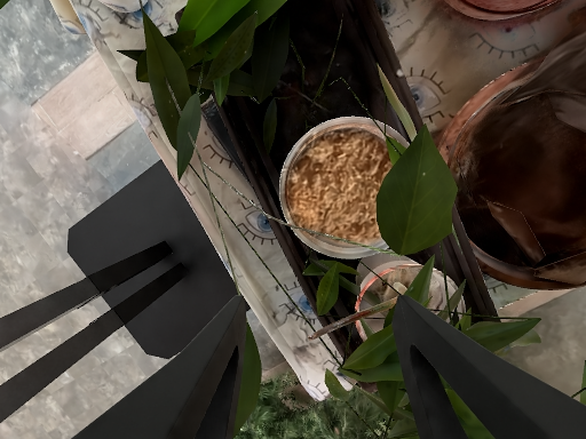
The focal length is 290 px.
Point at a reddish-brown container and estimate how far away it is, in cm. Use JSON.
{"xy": [559, 269], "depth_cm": 30.3}
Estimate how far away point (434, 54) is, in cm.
35.5
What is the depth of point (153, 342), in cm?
108.9
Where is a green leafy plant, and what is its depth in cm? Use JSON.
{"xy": [403, 218], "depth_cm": 11.3}
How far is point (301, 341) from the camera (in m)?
0.43
